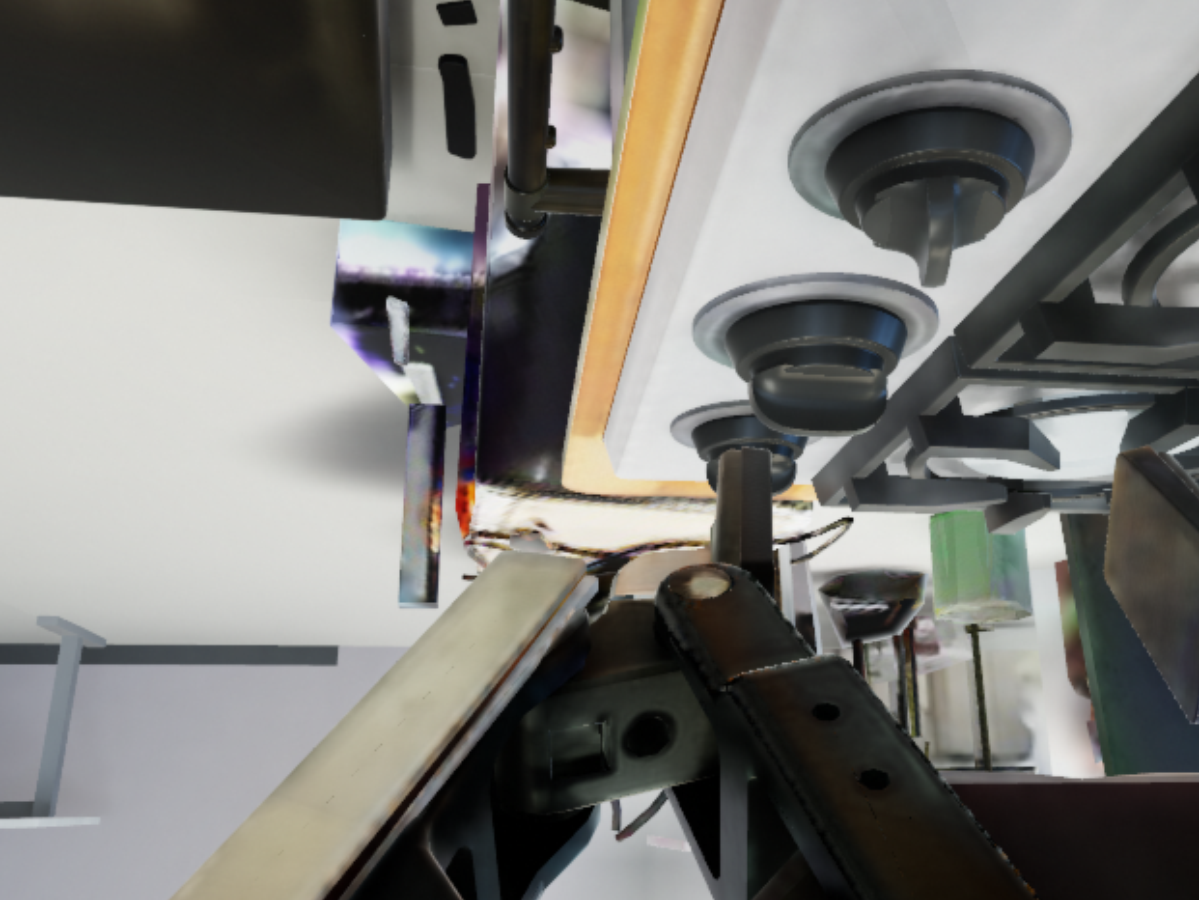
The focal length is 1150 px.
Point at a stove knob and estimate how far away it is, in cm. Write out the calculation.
Location: (896, 170)
Endpoints: (869, 238), (985, 110)
Size in pixels = √((985 - 869)² + (238 - 110)²) = 173 px
Real size ≈ 3.1 cm
Depth = focal length × real size / size in pixels = 1150 × 3.1 / 173 = 20.6 cm
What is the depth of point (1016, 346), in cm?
27.7
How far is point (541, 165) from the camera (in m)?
0.349
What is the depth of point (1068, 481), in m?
0.423
